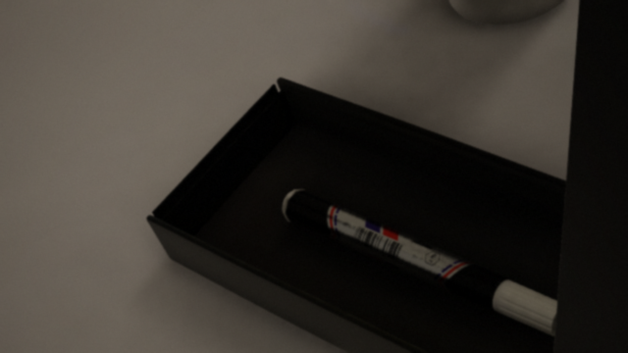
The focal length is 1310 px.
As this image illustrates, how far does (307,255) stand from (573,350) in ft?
0.629

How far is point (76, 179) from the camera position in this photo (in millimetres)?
673

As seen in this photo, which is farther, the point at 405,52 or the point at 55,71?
the point at 55,71

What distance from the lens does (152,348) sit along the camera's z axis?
22.84 inches

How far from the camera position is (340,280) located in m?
0.570

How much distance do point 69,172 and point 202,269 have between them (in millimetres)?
125

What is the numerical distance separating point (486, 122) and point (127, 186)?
18.3 centimetres

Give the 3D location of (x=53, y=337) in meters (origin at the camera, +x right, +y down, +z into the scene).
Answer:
(-0.120, 0.074, 0.603)

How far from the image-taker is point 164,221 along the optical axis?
0.598 metres

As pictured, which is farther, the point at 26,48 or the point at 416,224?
the point at 26,48

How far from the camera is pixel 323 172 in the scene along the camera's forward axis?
619 mm

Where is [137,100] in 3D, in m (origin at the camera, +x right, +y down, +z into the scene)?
(-0.094, -0.041, 0.700)

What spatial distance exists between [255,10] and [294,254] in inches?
7.26

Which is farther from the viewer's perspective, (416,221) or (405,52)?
(405,52)

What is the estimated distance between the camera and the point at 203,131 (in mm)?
667

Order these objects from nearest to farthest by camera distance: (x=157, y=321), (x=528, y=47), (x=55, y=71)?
(x=157, y=321), (x=528, y=47), (x=55, y=71)

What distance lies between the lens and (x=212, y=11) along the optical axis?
0.733 m

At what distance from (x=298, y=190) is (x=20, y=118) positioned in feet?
0.674

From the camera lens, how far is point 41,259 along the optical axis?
0.641 m

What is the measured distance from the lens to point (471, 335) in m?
0.530

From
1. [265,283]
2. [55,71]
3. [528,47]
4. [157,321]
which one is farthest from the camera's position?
[55,71]

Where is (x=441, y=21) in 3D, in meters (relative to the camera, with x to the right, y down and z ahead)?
(0.065, -0.079, 0.667)

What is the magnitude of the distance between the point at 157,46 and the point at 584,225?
414 millimetres
